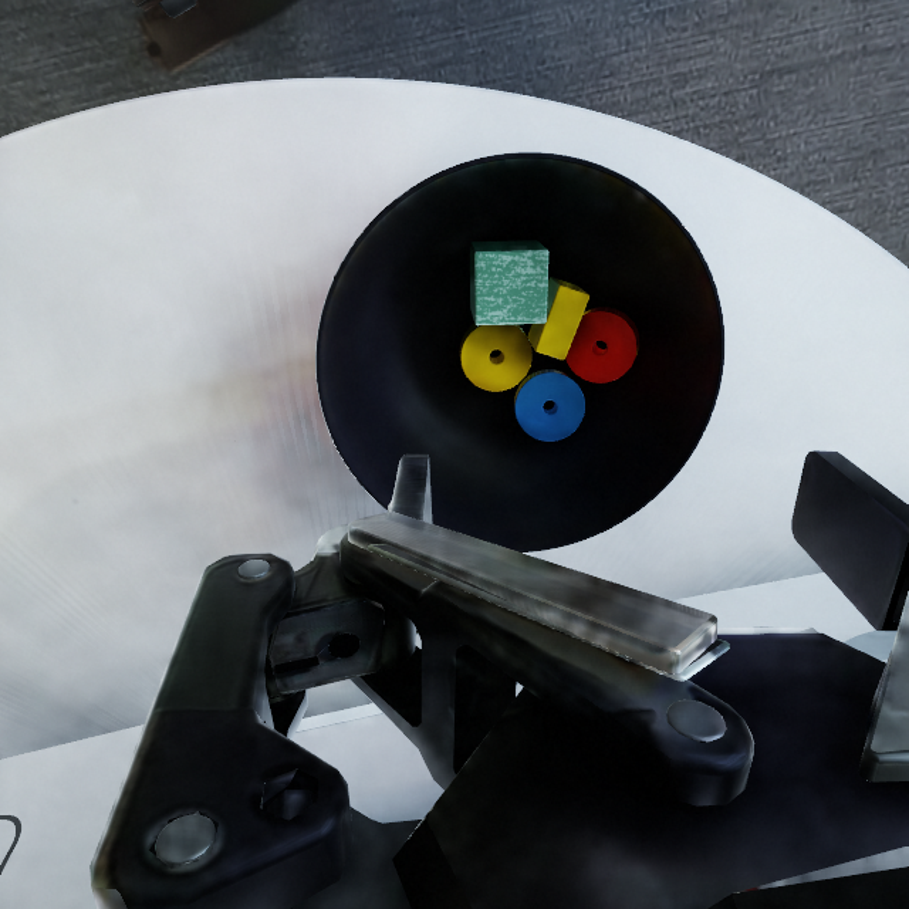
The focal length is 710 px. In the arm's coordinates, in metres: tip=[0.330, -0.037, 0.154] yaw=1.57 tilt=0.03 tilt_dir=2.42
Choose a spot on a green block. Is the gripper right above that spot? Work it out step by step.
Green block: pixel (524, 279)
Spot straight below the gripper: (517, 316)
Error right in the picture ≈ -0.002 m
Error up in the picture ≈ 0.023 m
Picture right, in the arm's axes = (cos(yaw), sin(yaw)) = (cos(1.57), sin(1.57)) = (0.001, 1.000)
Picture up, in the arm's axes = (-sin(yaw), cos(yaw)) = (-1.000, 0.001)
Move = error right × picture right + error up × picture up = -0.002 × (0.001, 1.000) + 0.023 × (-1.000, 0.001) = (-0.023, -0.002) m
Target = tip + move = (0.330, -0.037) + (-0.023, -0.002) = (0.307, -0.039) m
Distance to move = √((-0.023)² + (-0.002)²) = 0.023 m
Lined up (within 0.02 m)? 0.023 ≥ 0.02, so no
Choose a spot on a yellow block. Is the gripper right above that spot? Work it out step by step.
Yellow block: pixel (556, 335)
Spot straight below the gripper: (517, 316)
Error right in the picture ≈ 0.015 m
Error up in the picture ≈ -0.003 m
Picture right, in the arm's axes = (cos(yaw), sin(yaw)) = (cos(1.57), sin(1.57)) = (0.001, 1.000)
Picture up, in the arm's axes = (-sin(yaw), cos(yaw)) = (-1.000, 0.001)
Move = error right × picture right + error up × picture up = 0.015 × (0.001, 1.000) + (-0.003) × (-1.000, 0.001) = (0.003, 0.015) m
Target = tip + move = (0.330, -0.037) + (0.003, 0.015) = (0.333, -0.022) m
Distance to move = √(0.003² + 0.015²) = 0.015 m
Lined up (within 0.02 m)? 0.015 < 0.02, so yes
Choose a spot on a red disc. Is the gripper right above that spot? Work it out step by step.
Red disc: pixel (618, 323)
Spot straight below the gripper: (517, 316)
Error right in the picture ≈ 0.045 m
Error up in the picture ≈ 0.001 m
Picture right, in the arm's axes = (cos(yaw), sin(yaw)) = (cos(1.57), sin(1.57)) = (0.001, 1.000)
Picture up, in the arm's axes = (-sin(yaw), cos(yaw)) = (-1.000, 0.001)
Move = error right × picture right + error up × picture up = 0.045 × (0.001, 1.000) + 0.001 × (-1.000, 0.001) = (-0.001, 0.045) m
Target = tip + move = (0.330, -0.037) + (-0.001, 0.045) = (0.329, 0.008) m
Distance to move = √((-0.001)² + 0.045²) = 0.045 m
Lined up (within 0.02 m)? 0.045 ≥ 0.02, so no
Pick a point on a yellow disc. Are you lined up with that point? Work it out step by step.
Yellow disc: pixel (499, 377)
Spot straight below the gripper: (517, 316)
Error right in the picture ≈ -0.009 m
Error up in the picture ≈ -0.027 m
Picture right, in the arm's axes = (cos(yaw), sin(yaw)) = (cos(1.57), sin(1.57)) = (0.001, 1.000)
Picture up, in the arm's axes = (-sin(yaw), cos(yaw)) = (-1.000, 0.001)
Move = error right × picture right + error up × picture up = -0.009 × (0.001, 1.000) + (-0.027) × (-1.000, 0.001) = (0.027, -0.009) m
Target = tip + move = (0.330, -0.037) + (0.027, -0.009) = (0.357, -0.046) m
Distance to move = √(0.027² + (-0.009)²) = 0.028 m
Lined up (within 0.02 m)? 0.028 ≥ 0.02, so no
